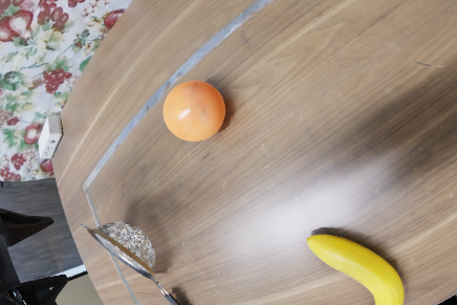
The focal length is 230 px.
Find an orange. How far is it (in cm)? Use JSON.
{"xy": [192, 117], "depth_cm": 24.2}
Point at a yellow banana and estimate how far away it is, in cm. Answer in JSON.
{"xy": [383, 283], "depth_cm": 19.2}
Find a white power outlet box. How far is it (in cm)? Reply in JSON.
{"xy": [52, 127], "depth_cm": 49.9}
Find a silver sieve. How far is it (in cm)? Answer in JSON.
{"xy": [147, 262], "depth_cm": 30.9}
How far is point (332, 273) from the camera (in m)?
0.250
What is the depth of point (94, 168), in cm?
44.5
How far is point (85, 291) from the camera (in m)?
1.206
